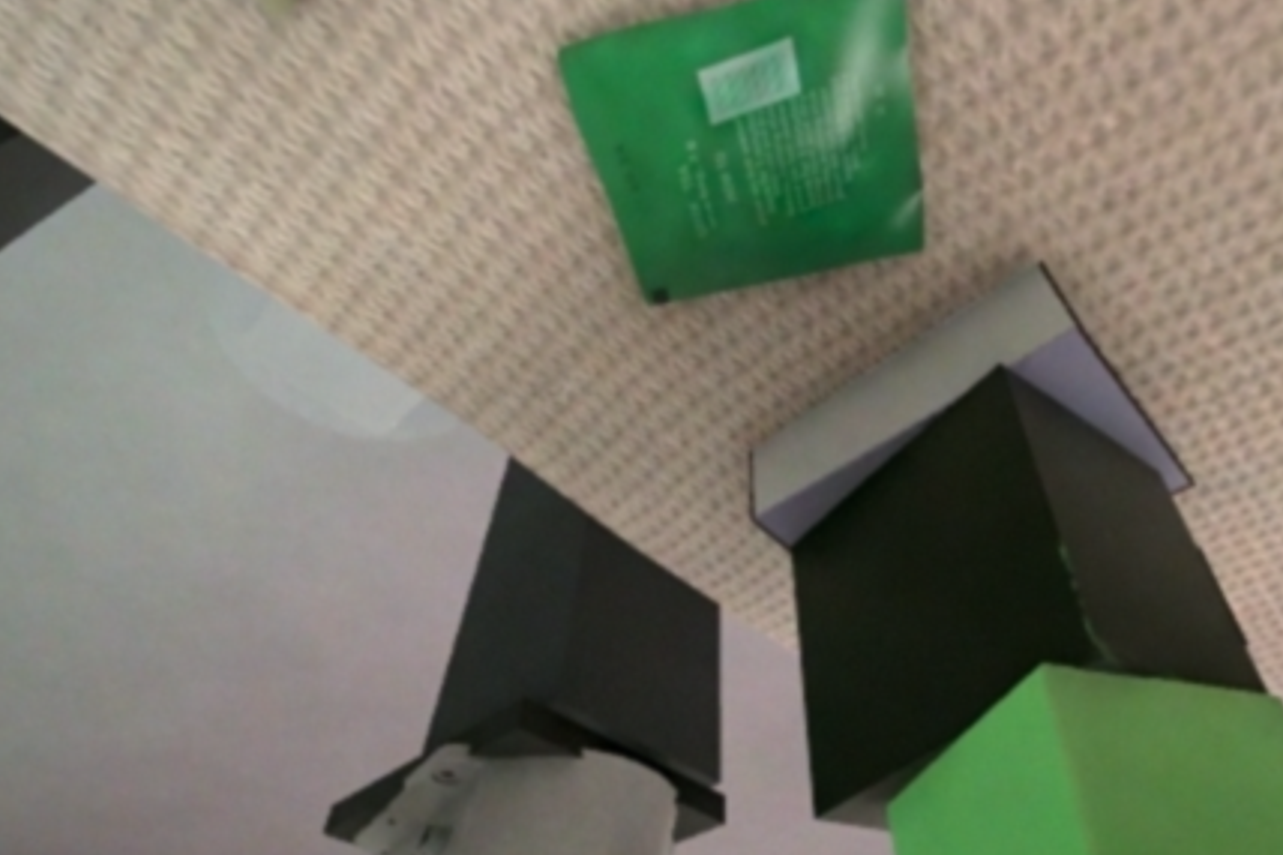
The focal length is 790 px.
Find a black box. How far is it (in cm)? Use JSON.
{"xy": [1092, 529], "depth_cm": 20.6}
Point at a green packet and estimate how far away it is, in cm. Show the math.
Location: (696, 112)
Endpoints: (603, 184), (913, 101)
Size in pixels = sqrt((913 - 603)**2 + (184 - 101)**2) = 321 px
Actual size ~ 9.5 cm
Depth = focal length * actual size / size in pixels = 790 * 9.5 / 321 = 23.4 cm
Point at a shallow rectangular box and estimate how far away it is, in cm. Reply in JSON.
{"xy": [813, 457], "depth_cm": 28.6}
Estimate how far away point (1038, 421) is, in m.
0.230
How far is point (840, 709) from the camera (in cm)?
23.3
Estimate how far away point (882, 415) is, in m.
0.274
